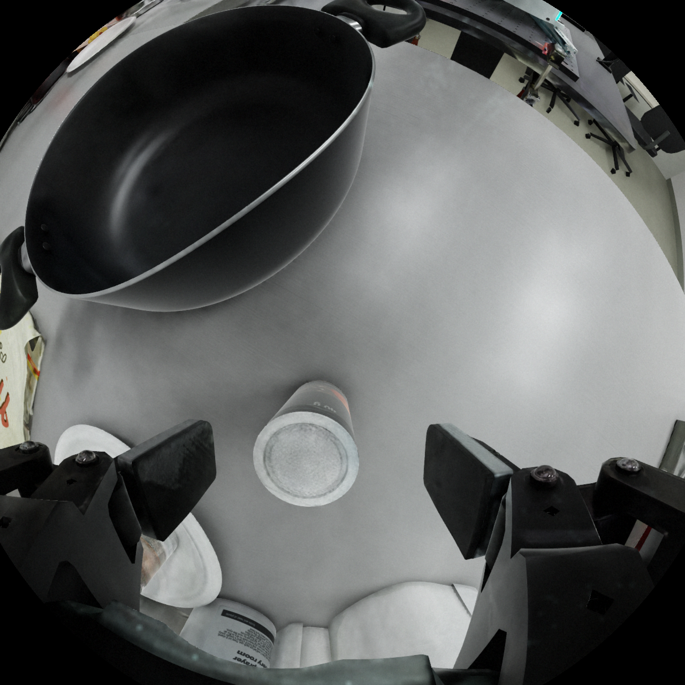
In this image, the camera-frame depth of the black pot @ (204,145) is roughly 0.183 m.
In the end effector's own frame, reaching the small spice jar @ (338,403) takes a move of 0.006 m to the right, 0.004 m up and 0.047 m forward.
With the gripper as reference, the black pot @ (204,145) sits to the left.
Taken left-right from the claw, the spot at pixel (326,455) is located 0.002 m to the right.
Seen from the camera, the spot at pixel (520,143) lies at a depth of 0.193 m.
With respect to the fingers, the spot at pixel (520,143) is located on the right.
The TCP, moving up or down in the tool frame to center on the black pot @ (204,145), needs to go 0.215 m up.
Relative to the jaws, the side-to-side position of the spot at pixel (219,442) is 0.085 m to the left.
